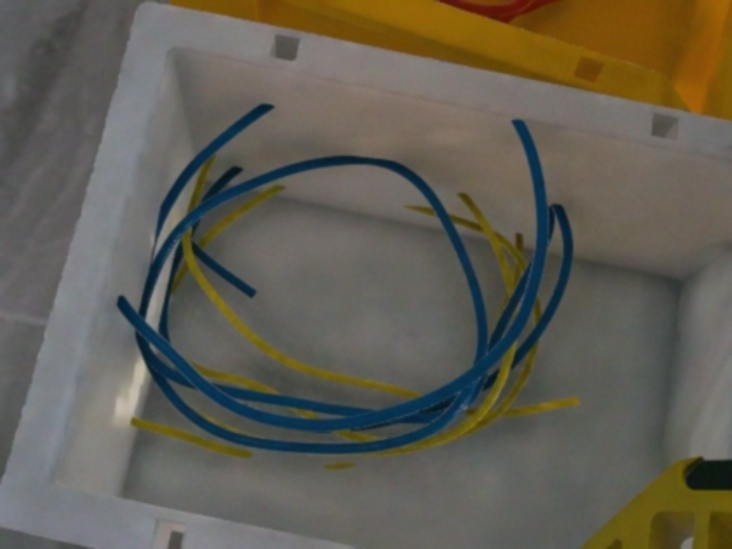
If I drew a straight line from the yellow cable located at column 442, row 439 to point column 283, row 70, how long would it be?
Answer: 99 mm.
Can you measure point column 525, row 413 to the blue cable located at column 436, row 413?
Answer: 38 mm.
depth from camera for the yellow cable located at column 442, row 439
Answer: 286 mm.
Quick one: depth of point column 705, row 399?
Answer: 297 mm.
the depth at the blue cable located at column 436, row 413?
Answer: 280 mm.
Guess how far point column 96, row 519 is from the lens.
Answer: 227 mm.
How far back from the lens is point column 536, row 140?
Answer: 268 mm.
